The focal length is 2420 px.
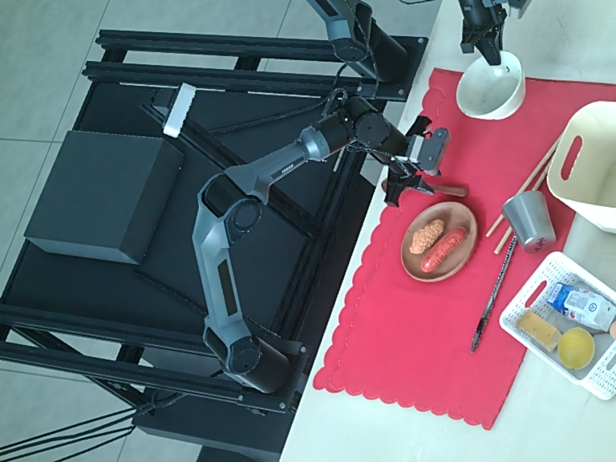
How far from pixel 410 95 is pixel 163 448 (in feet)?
4.369

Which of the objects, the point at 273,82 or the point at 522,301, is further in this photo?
the point at 273,82

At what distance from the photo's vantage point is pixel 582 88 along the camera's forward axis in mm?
4048

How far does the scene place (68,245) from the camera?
453.8 centimetres

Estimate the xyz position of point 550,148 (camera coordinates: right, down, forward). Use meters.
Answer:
(0.404, -0.137, 4.021)

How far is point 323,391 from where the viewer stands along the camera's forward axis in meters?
4.079

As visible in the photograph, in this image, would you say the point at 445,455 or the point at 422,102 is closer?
the point at 445,455

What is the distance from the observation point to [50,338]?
15.571 feet

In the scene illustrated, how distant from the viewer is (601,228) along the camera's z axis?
3.899m

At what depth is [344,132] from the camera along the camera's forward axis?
3.890m

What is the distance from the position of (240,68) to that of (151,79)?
193 millimetres

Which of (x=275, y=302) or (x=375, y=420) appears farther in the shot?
(x=275, y=302)

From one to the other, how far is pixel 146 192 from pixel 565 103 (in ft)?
2.809

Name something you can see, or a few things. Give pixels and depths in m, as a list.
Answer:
- black box (103, 213): 4.501 m
- bowl (496, 88): 4.075 m
- silver metal cup (521, 211): 3.914 m
- red sausage (427, 263): 4.026 m

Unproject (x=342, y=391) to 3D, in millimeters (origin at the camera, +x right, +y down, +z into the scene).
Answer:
(57, 270, 4055)

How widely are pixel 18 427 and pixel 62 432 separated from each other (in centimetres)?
14.5

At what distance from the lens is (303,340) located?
4.484 m

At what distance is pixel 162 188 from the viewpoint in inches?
177.50
